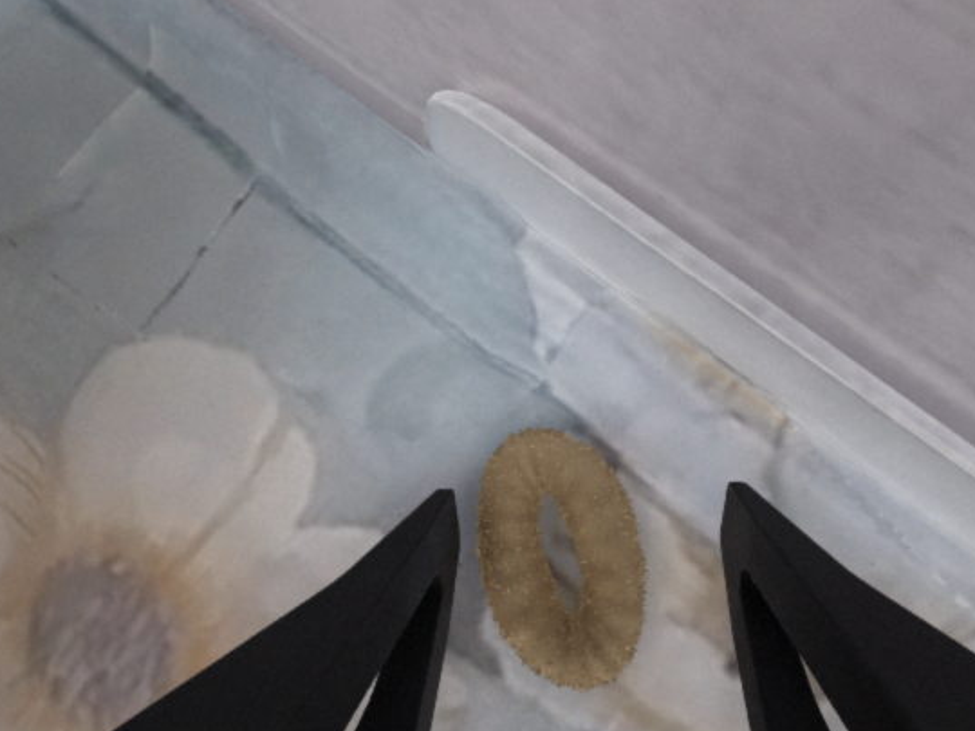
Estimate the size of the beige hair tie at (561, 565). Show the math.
Real size ≈ 4.7 cm
Edges: (538, 426), (582, 690)
Apparent size = √((582 - 538)² + (690 - 426)²) = 268 px
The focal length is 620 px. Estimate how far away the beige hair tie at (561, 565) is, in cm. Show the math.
Depth = focal length × real size / apparent size = 620 × 4.7 / 268 = 10.9 cm
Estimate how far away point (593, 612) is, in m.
0.111
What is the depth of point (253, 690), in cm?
5.9
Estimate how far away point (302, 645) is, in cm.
6.6
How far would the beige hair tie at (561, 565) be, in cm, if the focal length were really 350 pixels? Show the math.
Depth = focal length × real size / apparent size = 350 × 4.7 / 268 = 6.1 cm
